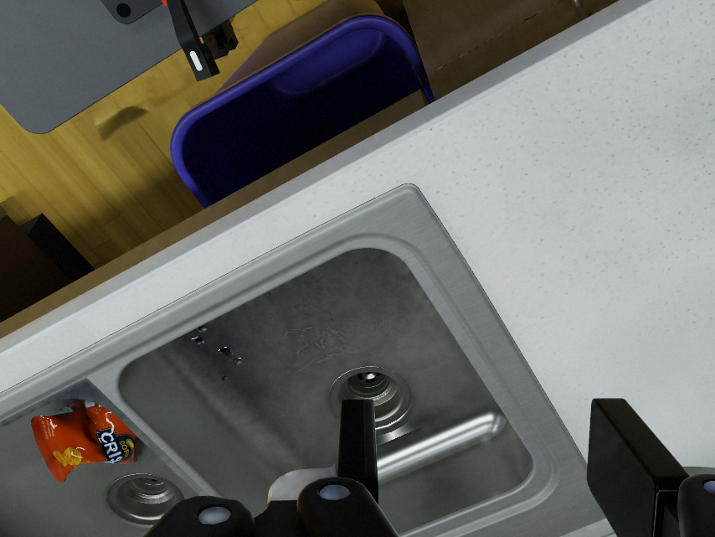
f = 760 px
Point (559, 351) appears at a camera distance of 0.820m.
Of point (643, 113) and point (570, 408), the one with the larger depth is point (570, 408).
Checking point (680, 307) against point (55, 144), the farther from the camera turns out to be point (55, 144).
